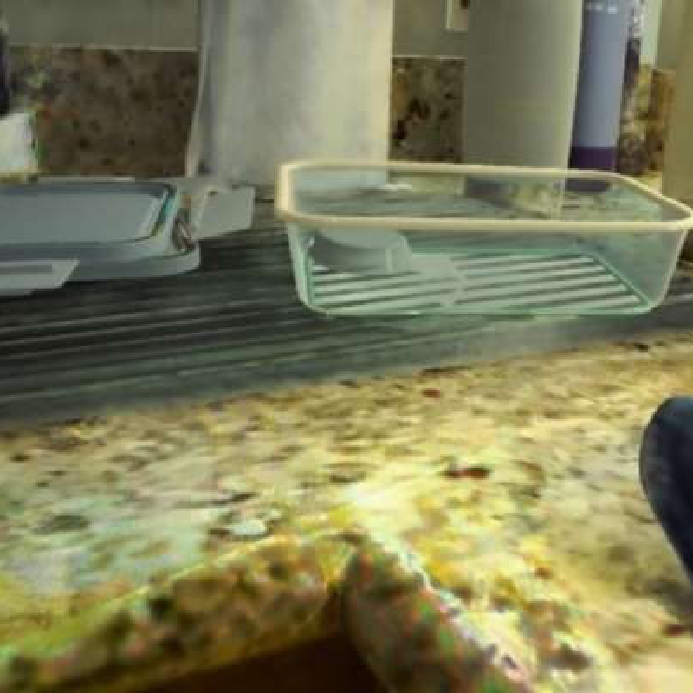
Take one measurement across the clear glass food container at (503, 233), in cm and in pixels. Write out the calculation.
Physical size ≈ 18.4 cm
Edge pixels: (289, 238), (684, 238)
Size in pixels = 684 − 289 = 395 px
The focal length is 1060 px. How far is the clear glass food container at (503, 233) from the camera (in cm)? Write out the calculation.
Depth = focal length × physical size / size in pixels = 1060 × 18.4 / 395 = 49.4 cm
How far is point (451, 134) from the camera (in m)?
1.004
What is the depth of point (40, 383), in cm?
40.5
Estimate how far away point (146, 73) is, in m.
0.844
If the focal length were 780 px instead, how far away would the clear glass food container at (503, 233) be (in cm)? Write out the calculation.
Depth = focal length × physical size / size in pixels = 780 × 18.4 / 395 = 36.3 cm
